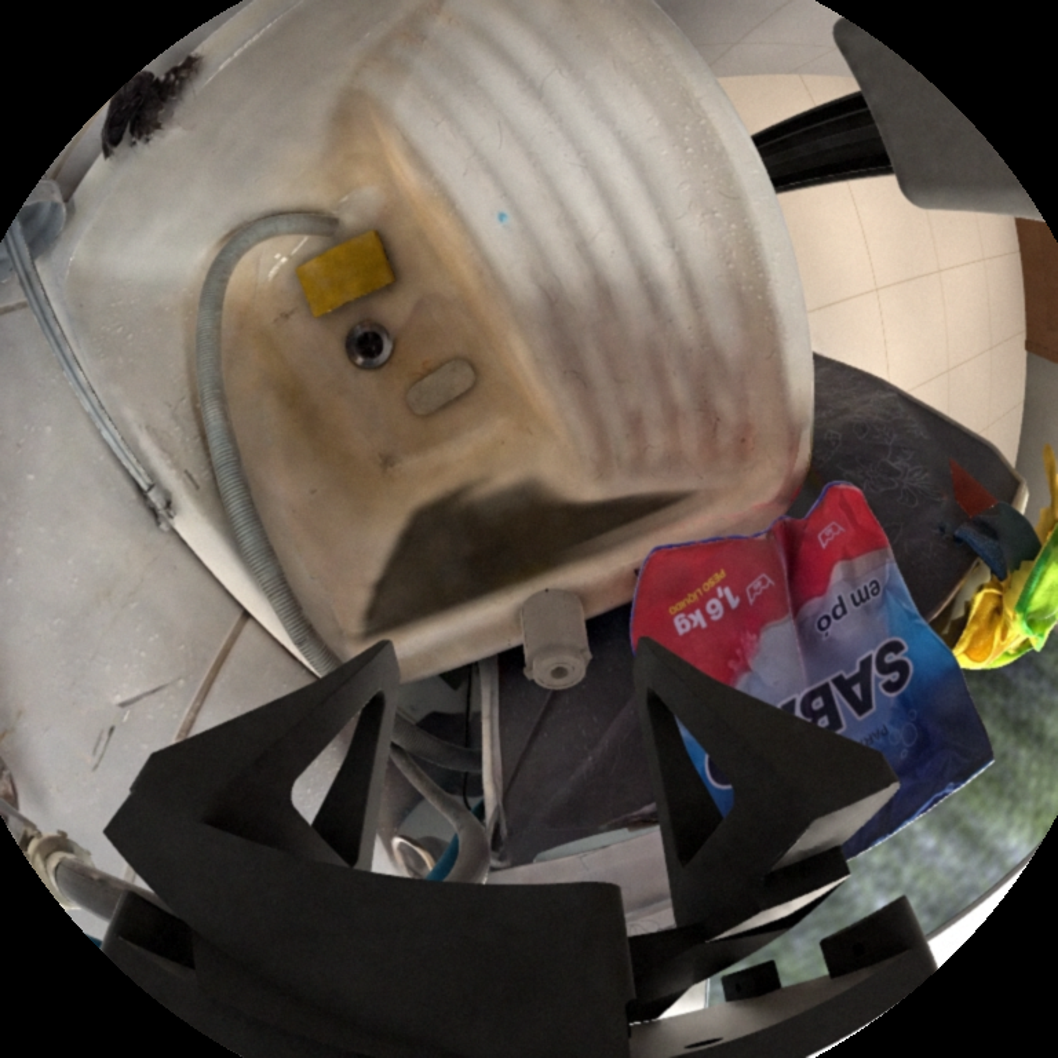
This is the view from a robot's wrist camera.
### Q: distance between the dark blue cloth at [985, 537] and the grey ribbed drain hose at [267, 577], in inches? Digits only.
22.4

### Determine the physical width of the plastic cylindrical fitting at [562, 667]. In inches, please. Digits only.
1.7

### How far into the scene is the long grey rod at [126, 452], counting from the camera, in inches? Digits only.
7.7

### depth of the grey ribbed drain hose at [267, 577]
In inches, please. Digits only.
11.0

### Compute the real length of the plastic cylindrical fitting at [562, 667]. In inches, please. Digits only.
2.8

